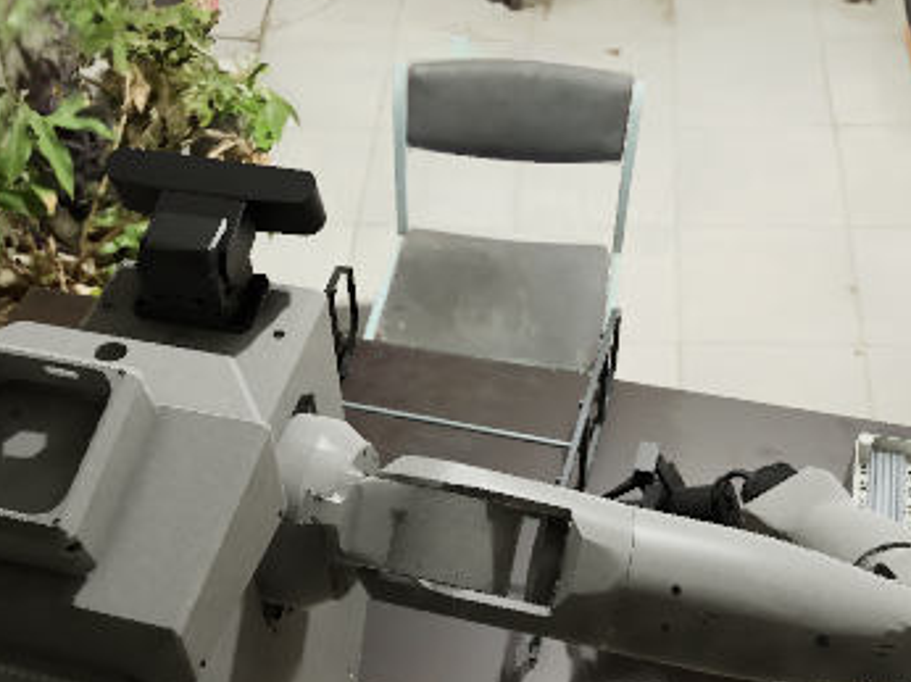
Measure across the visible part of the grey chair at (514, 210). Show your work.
Real span ~ 45.5 cm
Endpoints: (395, 195), (626, 225)
Apparent span = sqrt((626 - 395)**2 + (225 - 195)**2) = 233 px
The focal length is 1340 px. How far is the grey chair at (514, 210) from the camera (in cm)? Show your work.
Depth = focal length * real span / apparent span = 1340 * 45.5 / 233 = 261.7 cm
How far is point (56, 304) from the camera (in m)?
2.14
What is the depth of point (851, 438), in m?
1.81
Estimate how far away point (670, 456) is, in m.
1.82
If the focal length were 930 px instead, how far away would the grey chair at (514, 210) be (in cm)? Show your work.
Depth = focal length * real span / apparent span = 930 * 45.5 / 233 = 181.6 cm
